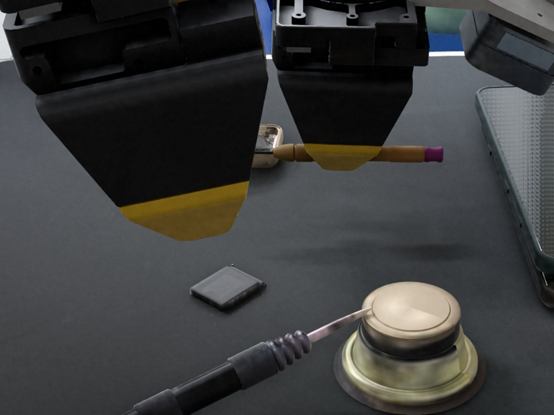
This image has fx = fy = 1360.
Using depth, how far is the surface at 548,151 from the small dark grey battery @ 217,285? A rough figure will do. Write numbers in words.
Nineteen centimetres.
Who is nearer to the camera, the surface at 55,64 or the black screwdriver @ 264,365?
The surface at 55,64.
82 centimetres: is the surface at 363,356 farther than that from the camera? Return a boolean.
False
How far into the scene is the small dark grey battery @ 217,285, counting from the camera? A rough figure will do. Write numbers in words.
Sixty-one centimetres.
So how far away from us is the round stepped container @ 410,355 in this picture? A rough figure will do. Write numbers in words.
Fifty-four centimetres.
